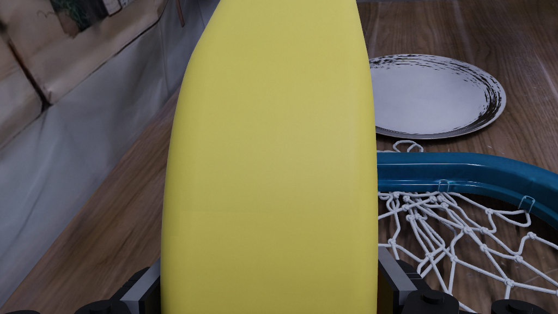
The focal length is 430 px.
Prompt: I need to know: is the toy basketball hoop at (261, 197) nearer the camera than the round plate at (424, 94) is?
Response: yep

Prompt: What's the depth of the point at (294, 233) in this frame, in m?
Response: 0.110 m.

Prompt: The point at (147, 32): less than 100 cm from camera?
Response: yep

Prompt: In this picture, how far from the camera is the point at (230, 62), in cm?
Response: The camera is 13.0 cm from the point at (230, 62).

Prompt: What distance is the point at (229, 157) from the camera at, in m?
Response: 0.114 m.

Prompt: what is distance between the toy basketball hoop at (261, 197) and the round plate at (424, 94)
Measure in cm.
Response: I get 62.9 cm.

